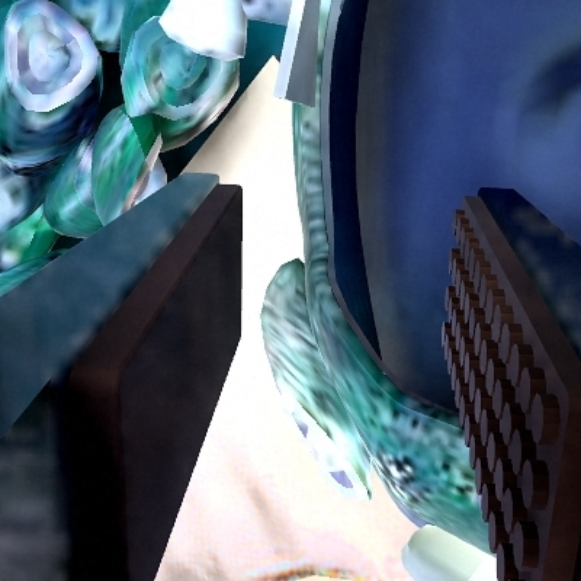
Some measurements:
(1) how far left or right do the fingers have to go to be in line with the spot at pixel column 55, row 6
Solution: Left: 6.3 centimetres
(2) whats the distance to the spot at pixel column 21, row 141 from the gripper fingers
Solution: 11.1 centimetres
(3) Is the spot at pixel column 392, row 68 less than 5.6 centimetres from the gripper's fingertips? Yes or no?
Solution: Yes
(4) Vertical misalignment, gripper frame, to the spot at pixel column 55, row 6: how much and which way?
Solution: Up: 3.0 centimetres
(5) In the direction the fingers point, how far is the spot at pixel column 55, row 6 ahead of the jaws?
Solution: 8.8 centimetres
